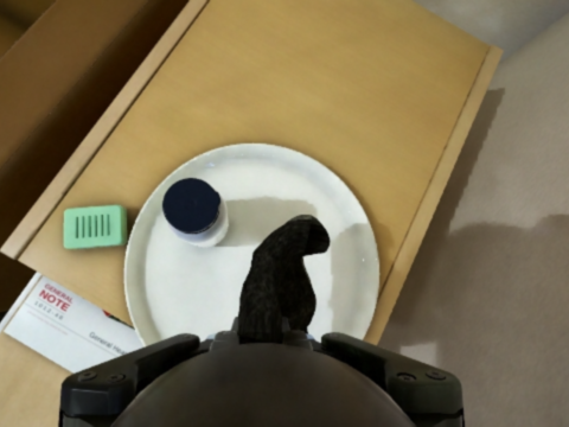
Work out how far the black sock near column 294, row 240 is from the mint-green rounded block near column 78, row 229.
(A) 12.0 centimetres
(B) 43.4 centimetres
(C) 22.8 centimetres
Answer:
C
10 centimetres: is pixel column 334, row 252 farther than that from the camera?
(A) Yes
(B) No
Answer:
A
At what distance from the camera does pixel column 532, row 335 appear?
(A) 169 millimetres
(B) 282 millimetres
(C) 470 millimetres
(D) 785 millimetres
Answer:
B
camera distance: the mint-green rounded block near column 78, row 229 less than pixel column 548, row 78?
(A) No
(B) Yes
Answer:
B
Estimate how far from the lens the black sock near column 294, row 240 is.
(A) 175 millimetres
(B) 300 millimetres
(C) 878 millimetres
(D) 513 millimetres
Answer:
A
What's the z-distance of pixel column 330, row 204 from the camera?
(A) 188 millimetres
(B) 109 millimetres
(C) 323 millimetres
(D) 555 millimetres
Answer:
C
